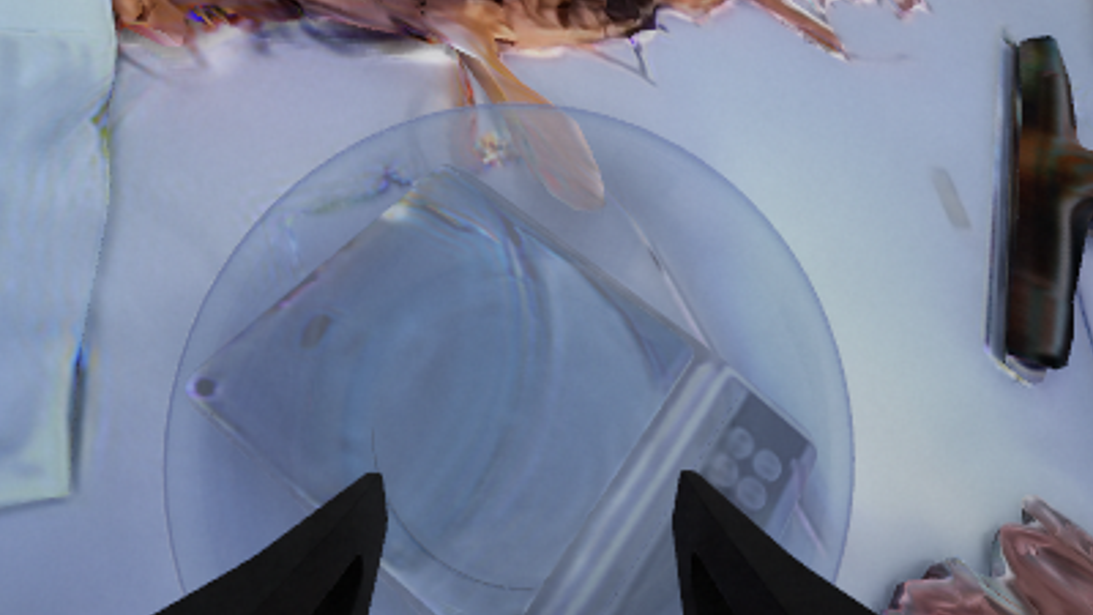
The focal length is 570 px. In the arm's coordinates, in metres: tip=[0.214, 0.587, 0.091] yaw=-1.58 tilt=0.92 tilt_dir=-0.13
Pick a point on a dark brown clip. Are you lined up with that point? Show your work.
Dark brown clip: pixel (1045, 236)
Going straight down, the gripper lands at: (492, 533)
Error right in the picture: about 0.319 m
Error up in the picture: about 0.183 m
Picture right, in the arm's axes = (cos(yaw), sin(yaw)) = (cos(-1.58), sin(-1.58)) = (-0.009, -1.000)
Picture up, in the arm's axes = (-sin(yaw), cos(yaw)) = (1.000, -0.009)
Move = error right * picture right + error up * picture up = 0.319 * (-0.009, -1.000) + 0.183 * (1.000, -0.009) = (0.180, -0.321) m
Target = tip + move = (0.214, 0.587) + (0.180, -0.321) = (0.394, 0.266) m
Length of the move = sqrt(0.180^2 + (-0.321)^2) = 0.368 m
Lined up (within 0.02 m)? 0.368 >= 0.02, so no
